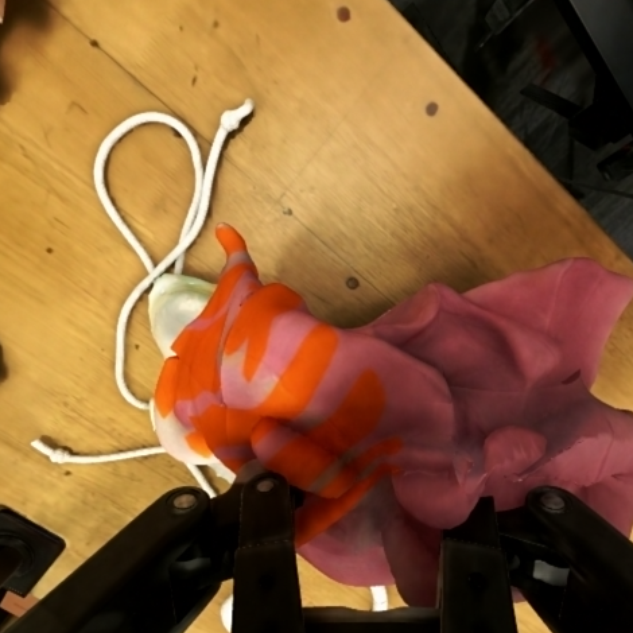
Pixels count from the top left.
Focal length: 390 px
is the pink orange cloth seen at x=384, y=485 nearer to camera compared to the thin white rope seen at x=205, y=183
Return a boolean. Answer: true
From where the camera stands, is the spot at x=127, y=540 or the spot at x=317, y=402 closer? Use a full sentence. Answer: Comparing how far the spot at x=127, y=540 and the spot at x=317, y=402 are from the camera, the nearer is the spot at x=127, y=540.
Out of the spot at x=423, y=264 and the spot at x=68, y=404, which is closer in? Use a full sentence. Answer: Comparing the spot at x=423, y=264 and the spot at x=68, y=404, the smaller distance from the camera belongs to the spot at x=423, y=264.
Camera distance of the spot at x=445, y=174? Tell me briefly. Answer: The depth at the spot at x=445, y=174 is 26.4 centimetres.
Is the camera closer to the spot at x=614, y=251 than to the spot at x=367, y=590? Return a boolean. Answer: true
